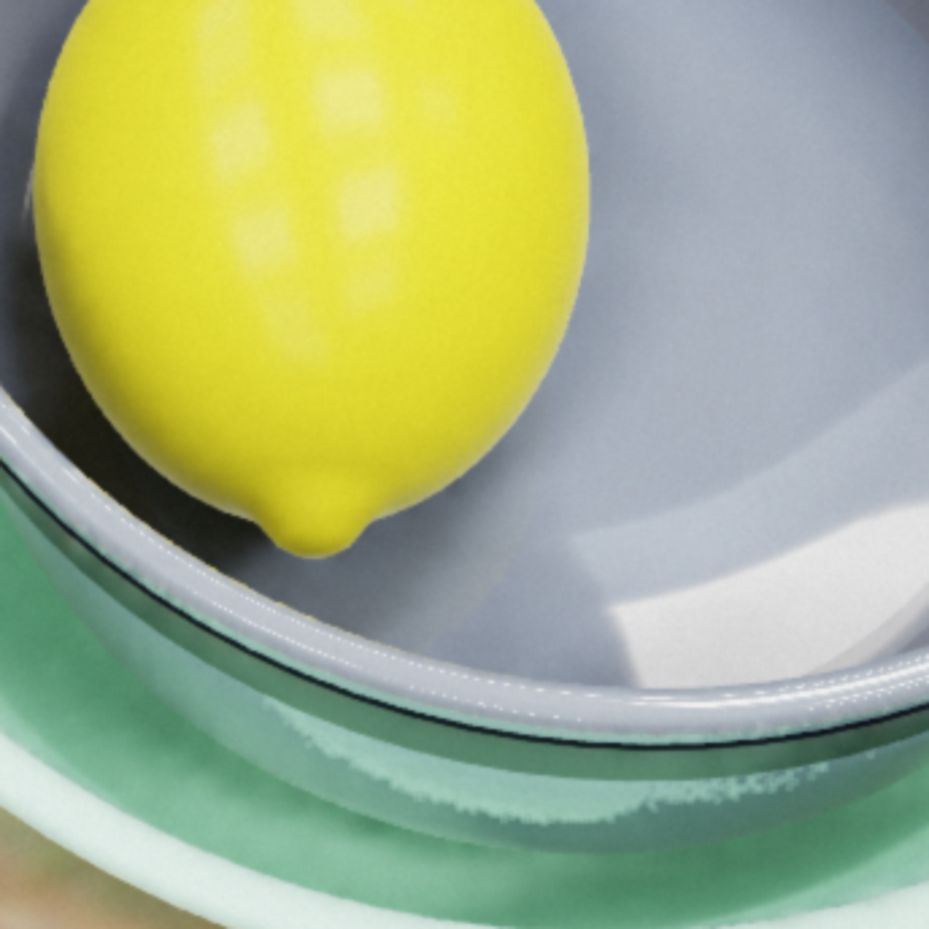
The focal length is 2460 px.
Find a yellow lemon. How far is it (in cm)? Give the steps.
Position in the image: (217, 260)
Edges: (67, 349), (559, 48)
Apparent span = √((559 - 67)² + (349 - 48)²) = 577 px
Real span ≈ 5.0 cm
Depth = focal length × real span / apparent span = 2460 × 5.0 / 577 = 21.3 cm
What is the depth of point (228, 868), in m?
0.178
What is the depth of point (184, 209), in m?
0.201
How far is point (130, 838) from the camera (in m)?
0.180
